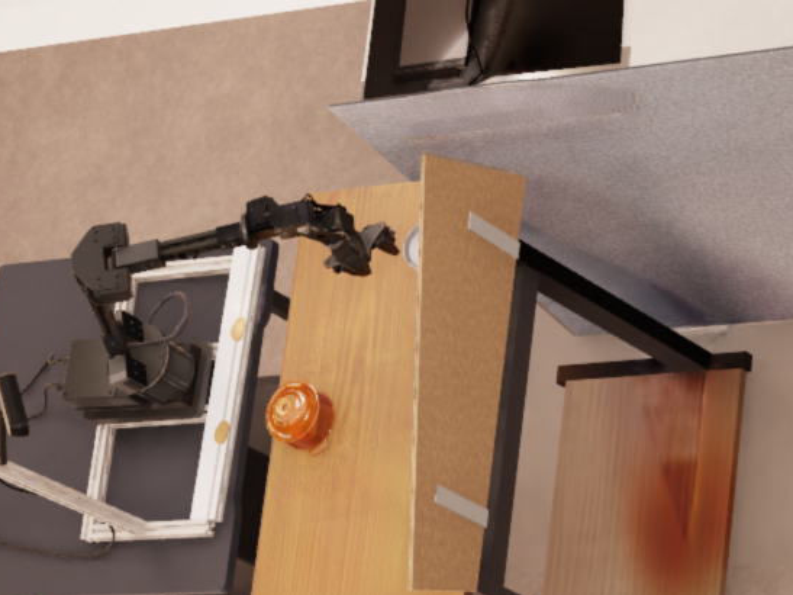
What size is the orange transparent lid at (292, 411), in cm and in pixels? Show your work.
True span ~ 8.6 cm
Edges: (292, 380), (292, 442)
Span in the image = 442 - 380 = 62 px
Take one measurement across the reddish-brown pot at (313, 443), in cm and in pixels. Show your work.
True span ~ 7.5 cm
Edges: (304, 449), (331, 401)
Span in the image = sqrt((331 - 304)**2 + (449 - 401)**2) = 55 px
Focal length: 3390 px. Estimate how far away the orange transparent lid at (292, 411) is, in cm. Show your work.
Depth = focal length * true span / span in the image = 3390 * 8.6 / 62 = 470.2 cm
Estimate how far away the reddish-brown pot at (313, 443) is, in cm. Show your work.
Depth = focal length * true span / span in the image = 3390 * 7.5 / 55 = 462.3 cm
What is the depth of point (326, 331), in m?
4.63
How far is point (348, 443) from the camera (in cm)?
455.4
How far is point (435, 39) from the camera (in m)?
4.64
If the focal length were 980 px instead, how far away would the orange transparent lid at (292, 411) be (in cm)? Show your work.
Depth = focal length * true span / span in the image = 980 * 8.6 / 62 = 135.9 cm
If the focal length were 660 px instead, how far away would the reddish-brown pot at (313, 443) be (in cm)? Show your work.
Depth = focal length * true span / span in the image = 660 * 7.5 / 55 = 90.0 cm
